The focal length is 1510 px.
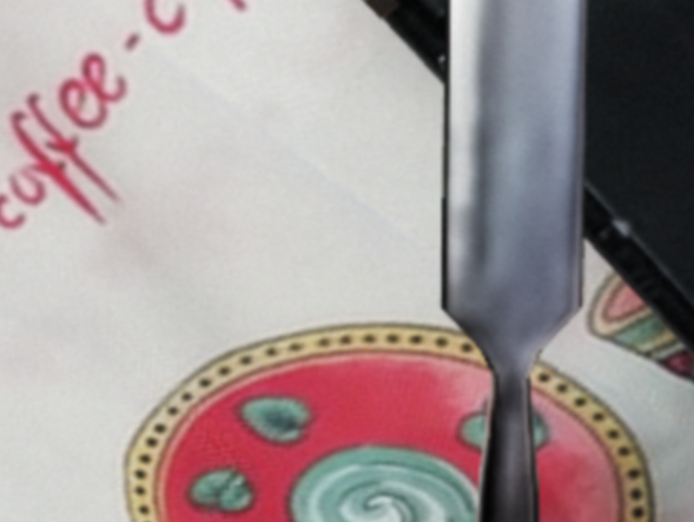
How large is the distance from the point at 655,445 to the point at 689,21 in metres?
0.08

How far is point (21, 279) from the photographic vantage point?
23.7cm

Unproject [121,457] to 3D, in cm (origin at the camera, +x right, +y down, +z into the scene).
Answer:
(-3.8, 3.3, 25.9)

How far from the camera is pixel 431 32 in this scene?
0.651 feet

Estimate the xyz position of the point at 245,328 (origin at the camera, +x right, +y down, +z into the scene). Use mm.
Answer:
(-16, 11, 241)

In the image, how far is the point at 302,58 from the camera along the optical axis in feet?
0.70

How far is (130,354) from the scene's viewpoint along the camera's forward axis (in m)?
0.24

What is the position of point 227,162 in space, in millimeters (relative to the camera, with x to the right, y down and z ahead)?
(-17, -14, 223)

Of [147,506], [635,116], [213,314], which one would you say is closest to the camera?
[635,116]

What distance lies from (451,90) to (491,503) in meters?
0.03

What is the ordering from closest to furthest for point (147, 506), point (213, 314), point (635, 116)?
1. point (635, 116)
2. point (213, 314)
3. point (147, 506)

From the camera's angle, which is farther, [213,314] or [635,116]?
[213,314]

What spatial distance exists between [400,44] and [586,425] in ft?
0.25

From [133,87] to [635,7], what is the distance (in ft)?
0.23

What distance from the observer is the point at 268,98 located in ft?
0.71

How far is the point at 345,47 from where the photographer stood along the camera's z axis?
0.21 metres

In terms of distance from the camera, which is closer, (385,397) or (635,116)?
(635,116)

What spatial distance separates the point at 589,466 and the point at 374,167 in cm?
6.9

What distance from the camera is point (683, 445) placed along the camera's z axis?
250 millimetres

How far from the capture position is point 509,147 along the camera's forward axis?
8.2cm

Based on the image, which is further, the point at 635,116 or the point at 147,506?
the point at 147,506

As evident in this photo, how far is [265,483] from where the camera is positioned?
26.1 cm

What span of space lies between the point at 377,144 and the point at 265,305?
0.03 metres
